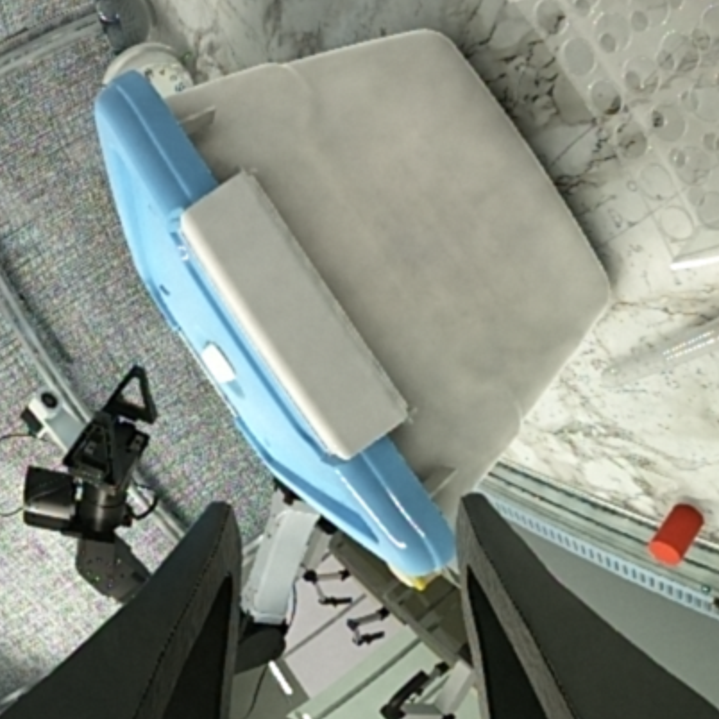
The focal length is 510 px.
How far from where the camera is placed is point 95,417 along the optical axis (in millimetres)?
439

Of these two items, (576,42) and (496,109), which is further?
(496,109)

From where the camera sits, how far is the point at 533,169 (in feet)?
0.757

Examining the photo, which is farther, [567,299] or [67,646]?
[67,646]

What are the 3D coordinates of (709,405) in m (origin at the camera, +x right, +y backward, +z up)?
(0.199, -0.244, -0.034)

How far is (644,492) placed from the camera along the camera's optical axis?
1.113 feet

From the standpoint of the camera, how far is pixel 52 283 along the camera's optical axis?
735 millimetres

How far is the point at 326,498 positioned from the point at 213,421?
0.689m

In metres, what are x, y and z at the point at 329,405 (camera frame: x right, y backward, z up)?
(-0.009, -0.159, -0.014)

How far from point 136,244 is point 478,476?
259 millimetres

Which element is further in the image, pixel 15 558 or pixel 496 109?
pixel 15 558

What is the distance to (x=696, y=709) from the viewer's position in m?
0.040

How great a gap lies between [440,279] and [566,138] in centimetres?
10.5

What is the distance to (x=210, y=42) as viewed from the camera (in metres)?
0.445

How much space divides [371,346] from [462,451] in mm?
56

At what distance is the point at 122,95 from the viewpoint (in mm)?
146

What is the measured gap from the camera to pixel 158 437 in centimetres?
87.9
